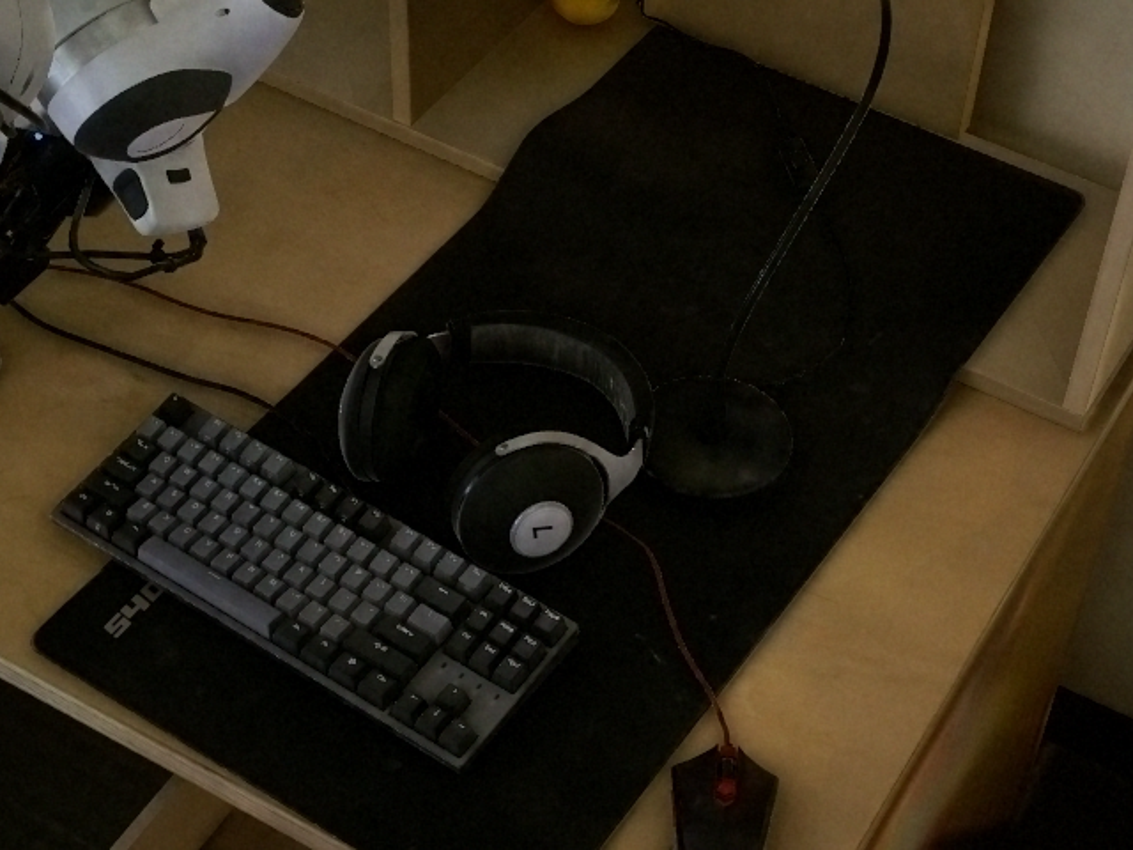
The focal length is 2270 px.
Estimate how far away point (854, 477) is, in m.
1.636
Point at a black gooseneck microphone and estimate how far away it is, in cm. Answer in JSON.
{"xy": [723, 422], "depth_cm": 161.2}
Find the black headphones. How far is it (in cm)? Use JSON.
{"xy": [554, 498], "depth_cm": 151.6}
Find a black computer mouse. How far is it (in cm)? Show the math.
Pixel: (717, 815)
Edge pixels: (671, 796), (777, 796)
Apparent span = 777 − 671 = 106 px
Physical span ≈ 6.7 cm
Distance = focal length × physical span / apparent span = 2270 × 6.7 / 106 = 143.5 cm
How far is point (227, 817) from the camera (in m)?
1.616
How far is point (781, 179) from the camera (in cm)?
182.5
